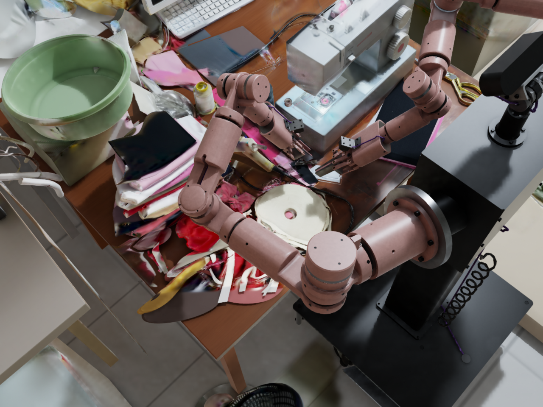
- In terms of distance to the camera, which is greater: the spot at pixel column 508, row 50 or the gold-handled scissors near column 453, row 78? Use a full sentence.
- In terms of distance to the camera, between the spot at pixel column 508, row 50 and the gold-handled scissors near column 453, row 78 the larger belongs to the gold-handled scissors near column 453, row 78.
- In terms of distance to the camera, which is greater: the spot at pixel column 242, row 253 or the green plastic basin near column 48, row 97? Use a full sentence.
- In terms of distance to the camera, between the spot at pixel column 242, row 253 and the green plastic basin near column 48, row 97 the larger belongs to the green plastic basin near column 48, row 97.
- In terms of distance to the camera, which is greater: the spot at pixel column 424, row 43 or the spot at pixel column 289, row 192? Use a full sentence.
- In terms of distance to the camera, between the spot at pixel column 424, row 43 and the spot at pixel column 289, row 192 the larger belongs to the spot at pixel column 289, row 192.
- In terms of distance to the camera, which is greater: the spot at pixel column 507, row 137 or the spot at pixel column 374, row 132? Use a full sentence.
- In terms of distance to the camera, between the spot at pixel column 507, row 137 and the spot at pixel column 374, row 132 the larger belongs to the spot at pixel column 374, row 132.
